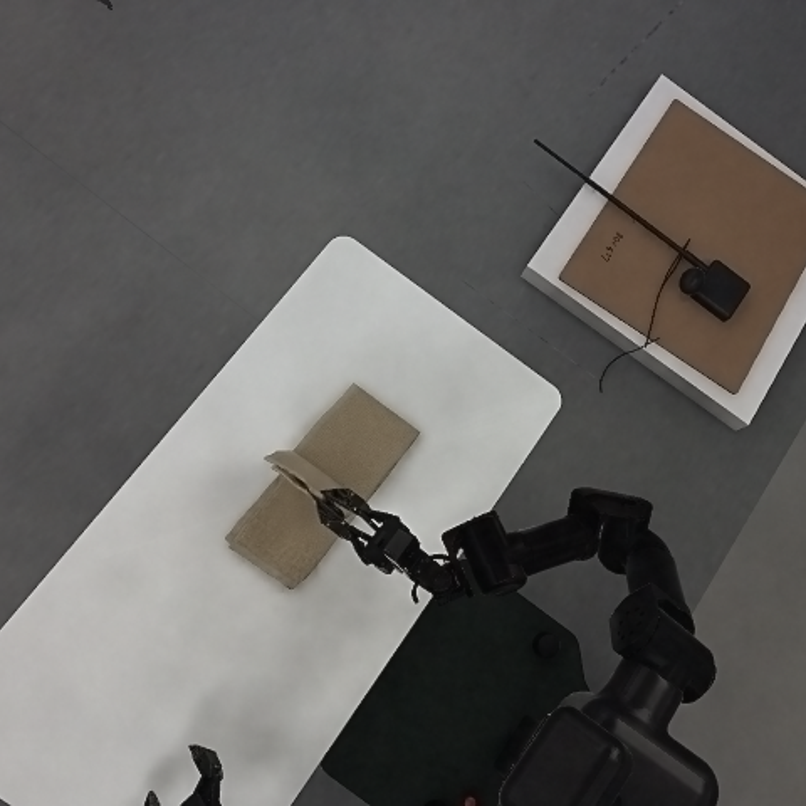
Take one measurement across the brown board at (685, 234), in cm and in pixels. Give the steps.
True size ≈ 67.7 cm
Edge pixels: (615, 188), (787, 300)
Apparent size = √((787 - 615)² + (300 - 188)²) = 205 px
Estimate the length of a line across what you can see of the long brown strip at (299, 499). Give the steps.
True size ≈ 39.4 cm
Edge pixels: (250, 562), (377, 401)
Apparent size = √((377 - 250)² + (562 - 401)²) = 205 px
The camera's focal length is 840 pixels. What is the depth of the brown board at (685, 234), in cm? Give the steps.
Depth = focal length × true size / apparent size = 840 × 67.7 / 205 = 277.4 cm
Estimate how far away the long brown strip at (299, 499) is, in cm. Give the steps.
Depth = focal length × true size / apparent size = 840 × 39.4 / 205 = 161.4 cm
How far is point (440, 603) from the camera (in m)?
1.352
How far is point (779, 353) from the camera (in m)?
2.741
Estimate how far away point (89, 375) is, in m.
2.361
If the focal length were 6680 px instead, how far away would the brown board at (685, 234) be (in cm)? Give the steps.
Depth = focal length × true size / apparent size = 6680 × 67.7 / 205 = 2206.0 cm
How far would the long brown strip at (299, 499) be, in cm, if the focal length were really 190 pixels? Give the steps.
Depth = focal length × true size / apparent size = 190 × 39.4 / 205 = 36.5 cm
